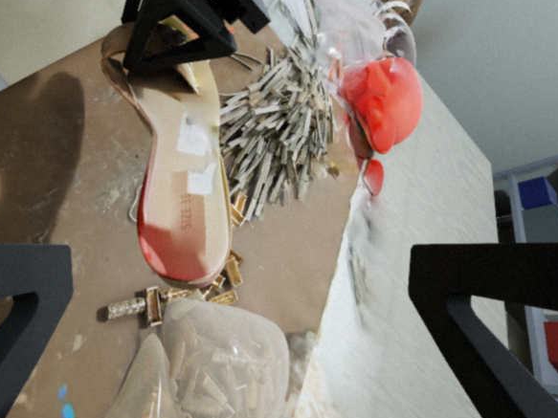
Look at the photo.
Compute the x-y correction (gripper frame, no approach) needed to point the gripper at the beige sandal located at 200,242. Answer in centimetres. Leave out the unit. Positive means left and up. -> [2.1, -2.9]
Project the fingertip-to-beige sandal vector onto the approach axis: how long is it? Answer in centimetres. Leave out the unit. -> 9.7
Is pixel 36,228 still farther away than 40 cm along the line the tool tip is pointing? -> No
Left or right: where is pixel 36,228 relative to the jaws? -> left
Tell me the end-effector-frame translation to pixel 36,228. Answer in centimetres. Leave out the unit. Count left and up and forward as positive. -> [18.2, -5.6, 20.5]
